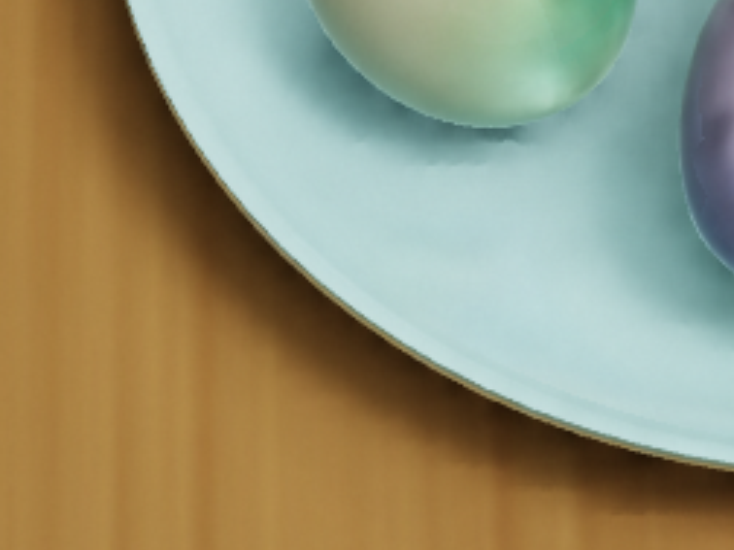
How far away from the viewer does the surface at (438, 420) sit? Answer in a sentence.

From the lens, the surface at (438, 420) is about 0.711 meters away.

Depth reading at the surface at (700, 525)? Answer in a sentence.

The z-distance from the camera to the surface at (700, 525) is 0.698 meters.

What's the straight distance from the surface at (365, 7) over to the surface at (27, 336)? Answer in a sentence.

The surface at (365, 7) and the surface at (27, 336) sit about 0.077 meters from each other.

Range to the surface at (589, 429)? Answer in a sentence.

The picture puts the surface at (589, 429) at a depth of 0.683 meters.

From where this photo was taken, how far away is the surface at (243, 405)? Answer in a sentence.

Seen from the camera, the surface at (243, 405) lies at a depth of 0.715 meters.

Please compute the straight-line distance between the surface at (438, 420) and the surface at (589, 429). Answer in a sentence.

The distance separating the surface at (438, 420) and the surface at (589, 429) is roughly 0.036 meters.

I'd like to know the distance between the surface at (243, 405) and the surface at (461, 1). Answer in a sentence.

From the surface at (243, 405) to the surface at (461, 1) it is 0.074 meters.

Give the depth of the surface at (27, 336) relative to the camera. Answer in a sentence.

Relative to the camera, the surface at (27, 336) sits at a depth of 0.724 meters.

